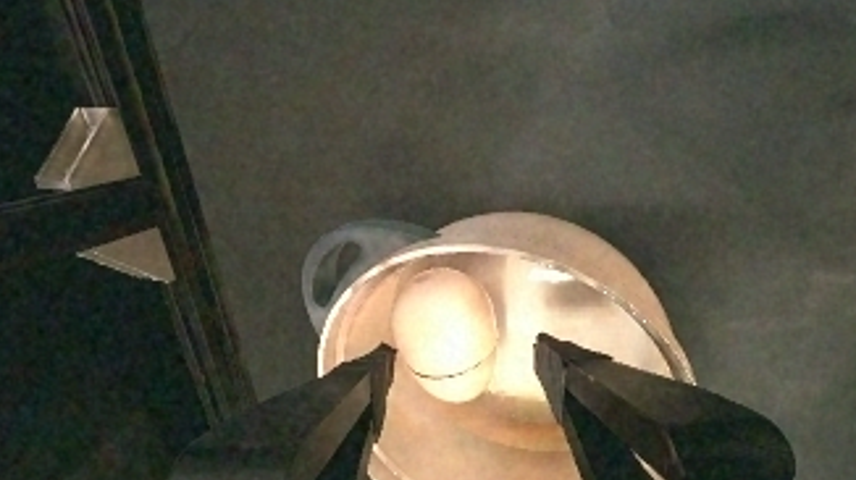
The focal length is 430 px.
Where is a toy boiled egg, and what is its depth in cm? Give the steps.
Position in the image: (447, 300)
Edge pixels: (419, 273), (467, 369)
Size in the image = sqrt((467 - 419)^2 + (369 - 273)^2) = 107 px
True size: about 3.8 cm
Distance from the camera = focal length * true size / size in the image = 430 * 3.8 / 107 = 15.3 cm
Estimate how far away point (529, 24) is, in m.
0.132
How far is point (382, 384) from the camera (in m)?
0.126
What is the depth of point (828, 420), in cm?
15.2
